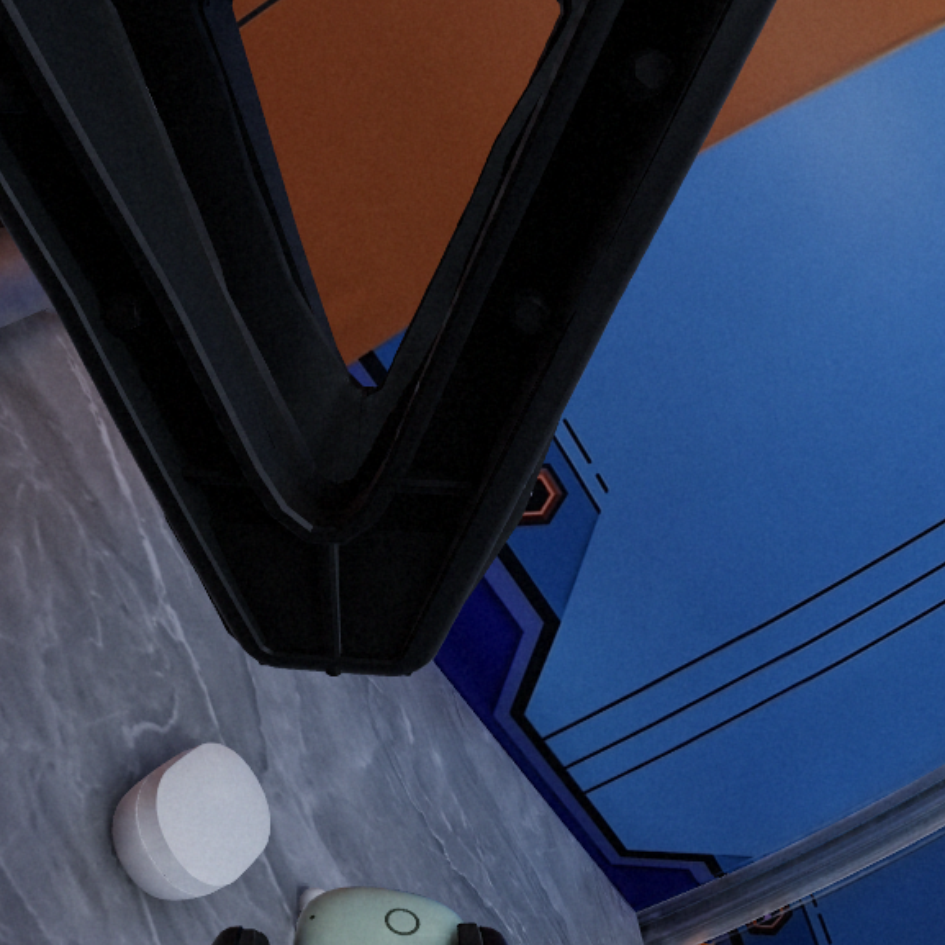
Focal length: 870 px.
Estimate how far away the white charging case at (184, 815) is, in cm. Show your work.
Actual span ≈ 4.1 cm
Edge pixels: (154, 770), (230, 884)
Apparent span = √((230 - 154)² + (884 - 770)²) = 137 px
Distance = focal length · actual span / apparent span = 870 · 4.1 / 137 = 26.0 cm
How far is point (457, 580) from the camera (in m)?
0.061
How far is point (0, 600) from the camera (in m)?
0.253
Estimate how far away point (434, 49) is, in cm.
42.6
